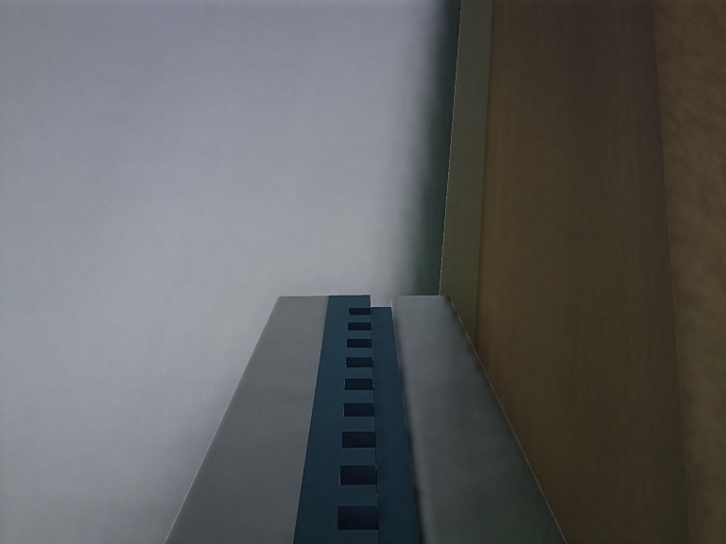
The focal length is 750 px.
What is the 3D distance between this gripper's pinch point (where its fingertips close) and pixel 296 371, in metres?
0.022

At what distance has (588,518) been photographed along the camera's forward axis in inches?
2.97

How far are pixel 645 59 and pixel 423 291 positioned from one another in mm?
49

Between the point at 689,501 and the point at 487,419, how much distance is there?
4.8 cm

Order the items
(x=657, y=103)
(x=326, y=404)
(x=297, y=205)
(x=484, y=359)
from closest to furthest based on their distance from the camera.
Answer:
(x=326, y=404) → (x=484, y=359) → (x=657, y=103) → (x=297, y=205)

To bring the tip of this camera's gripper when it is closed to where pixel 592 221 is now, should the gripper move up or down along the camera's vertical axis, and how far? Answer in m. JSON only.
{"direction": "up", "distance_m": 0.020}

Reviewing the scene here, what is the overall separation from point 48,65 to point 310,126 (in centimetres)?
4.2

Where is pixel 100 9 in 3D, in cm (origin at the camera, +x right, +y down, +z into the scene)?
(-4.3, -4.3, 12.3)

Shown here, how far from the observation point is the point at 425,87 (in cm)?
13.6

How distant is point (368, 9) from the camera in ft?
0.451

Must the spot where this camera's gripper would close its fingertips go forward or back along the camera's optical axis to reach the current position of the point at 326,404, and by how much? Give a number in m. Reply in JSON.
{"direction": "back", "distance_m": 0.026}

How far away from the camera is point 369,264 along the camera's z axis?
0.124 meters

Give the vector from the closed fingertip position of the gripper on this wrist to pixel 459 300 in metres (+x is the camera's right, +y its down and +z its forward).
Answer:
(0.011, -0.010, 0.011)

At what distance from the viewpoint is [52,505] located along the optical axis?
0.101 metres

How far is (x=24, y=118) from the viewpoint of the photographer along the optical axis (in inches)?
4.50

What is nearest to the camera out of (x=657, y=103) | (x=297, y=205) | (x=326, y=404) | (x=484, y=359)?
(x=326, y=404)

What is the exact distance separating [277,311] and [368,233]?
0.058m

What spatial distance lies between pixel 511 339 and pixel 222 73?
0.073 meters

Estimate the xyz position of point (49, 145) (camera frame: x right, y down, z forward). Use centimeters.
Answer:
(-4.8, -1.9, 11.4)

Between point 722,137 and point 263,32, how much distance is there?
7.6 cm

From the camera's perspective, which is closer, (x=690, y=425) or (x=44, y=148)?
(x=690, y=425)

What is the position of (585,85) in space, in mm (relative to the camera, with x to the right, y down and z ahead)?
(29, -25, 99)

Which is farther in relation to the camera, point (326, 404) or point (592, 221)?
point (592, 221)

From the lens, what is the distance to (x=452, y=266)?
92 millimetres

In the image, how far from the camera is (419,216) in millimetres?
129

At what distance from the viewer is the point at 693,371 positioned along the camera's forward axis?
89 millimetres

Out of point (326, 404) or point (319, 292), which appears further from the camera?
point (319, 292)
